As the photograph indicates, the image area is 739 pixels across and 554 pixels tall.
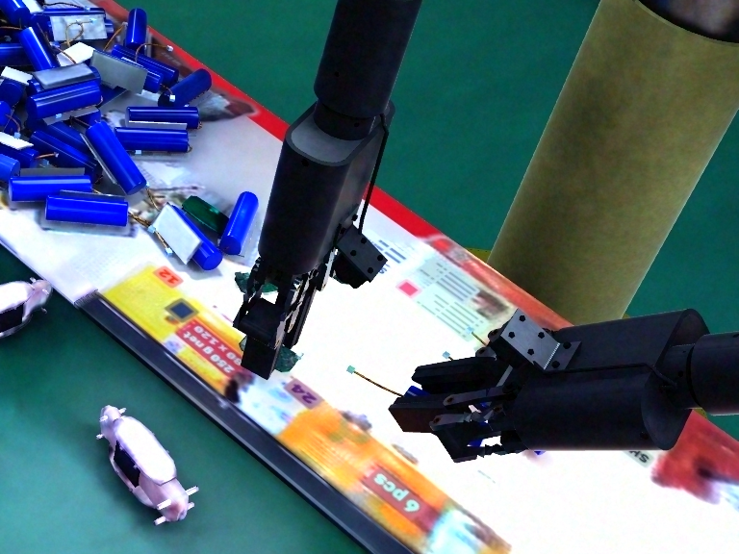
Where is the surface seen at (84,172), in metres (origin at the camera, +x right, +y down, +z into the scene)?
(-0.234, -0.086, 0.983)

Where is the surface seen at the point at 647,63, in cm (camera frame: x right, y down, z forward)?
(24.0, -18.4, 103.6)

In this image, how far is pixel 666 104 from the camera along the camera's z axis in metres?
1.050

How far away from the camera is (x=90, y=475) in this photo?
79.3cm

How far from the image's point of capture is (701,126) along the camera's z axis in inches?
42.09

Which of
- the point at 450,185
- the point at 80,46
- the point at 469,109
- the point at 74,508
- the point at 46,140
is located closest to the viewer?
the point at 74,508

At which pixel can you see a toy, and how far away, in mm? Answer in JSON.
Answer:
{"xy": [14, 299], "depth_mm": 845}

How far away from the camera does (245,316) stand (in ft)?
2.641

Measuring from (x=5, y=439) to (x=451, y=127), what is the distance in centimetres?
188.4

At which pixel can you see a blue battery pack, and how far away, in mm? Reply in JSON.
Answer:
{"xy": [167, 217], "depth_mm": 971}

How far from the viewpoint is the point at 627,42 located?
1041 millimetres

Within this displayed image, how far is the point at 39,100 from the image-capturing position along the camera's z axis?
1.000 metres

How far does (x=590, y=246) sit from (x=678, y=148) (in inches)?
5.28

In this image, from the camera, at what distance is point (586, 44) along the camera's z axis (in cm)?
109.8

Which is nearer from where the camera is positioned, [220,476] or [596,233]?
[220,476]

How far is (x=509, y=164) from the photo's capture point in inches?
99.77

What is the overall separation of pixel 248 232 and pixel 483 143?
161.7 centimetres

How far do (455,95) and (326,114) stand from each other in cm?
199.7

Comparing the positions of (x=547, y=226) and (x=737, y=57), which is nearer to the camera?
(x=737, y=57)
